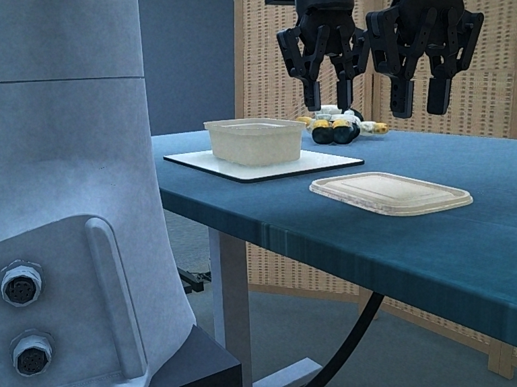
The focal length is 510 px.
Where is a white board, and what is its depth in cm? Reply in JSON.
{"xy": [219, 164], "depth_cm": 80.8}
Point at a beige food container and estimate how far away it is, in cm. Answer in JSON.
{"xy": [248, 148], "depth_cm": 77.1}
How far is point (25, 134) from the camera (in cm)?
20.5
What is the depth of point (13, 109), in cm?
20.3
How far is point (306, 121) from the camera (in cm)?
109.9
